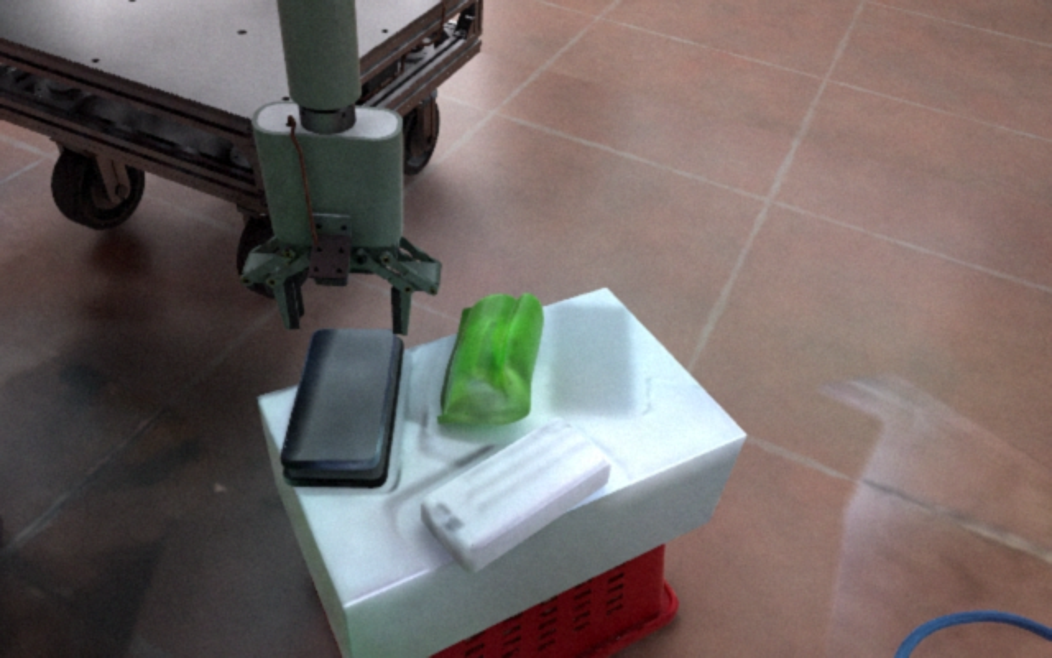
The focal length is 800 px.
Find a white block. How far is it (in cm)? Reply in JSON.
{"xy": [493, 494], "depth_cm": 57.9}
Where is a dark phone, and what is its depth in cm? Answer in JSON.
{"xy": [354, 398], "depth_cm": 65.0}
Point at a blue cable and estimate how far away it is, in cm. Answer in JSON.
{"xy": [947, 620], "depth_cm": 91.9}
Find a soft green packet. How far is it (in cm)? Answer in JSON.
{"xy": [493, 359], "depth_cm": 65.2}
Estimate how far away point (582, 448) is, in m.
0.616
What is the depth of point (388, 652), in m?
0.610
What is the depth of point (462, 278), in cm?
131.4
